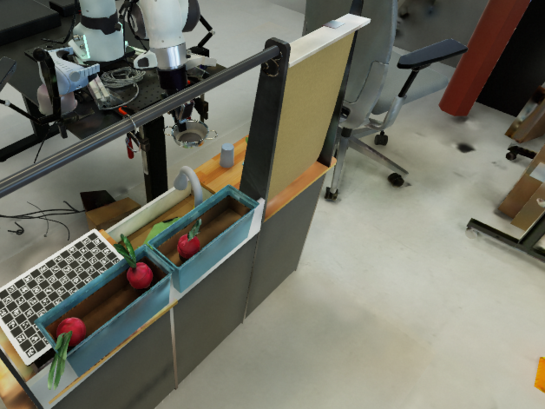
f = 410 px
Q1. Can you measure the spot at (335, 193) to the spot at (339, 372)? In feet, please. Just the number.
A1. 2.8

Q2. Can you measure the spot at (299, 118) to the spot at (358, 78)? In feet, please. Just the number.
A2. 2.4

Q3. Can you measure the spot at (182, 334) to the spot at (482, 170)? In feet, please. Just the number.
A3. 6.3

Q4. What's the depth of the spot at (339, 372) in this frame? In feet, please. Just the number.
A4. 5.0

Q5. How much farther off is the spot at (482, 170) than the spot at (59, 355)? In feet, please. Just the number.
A5. 5.8

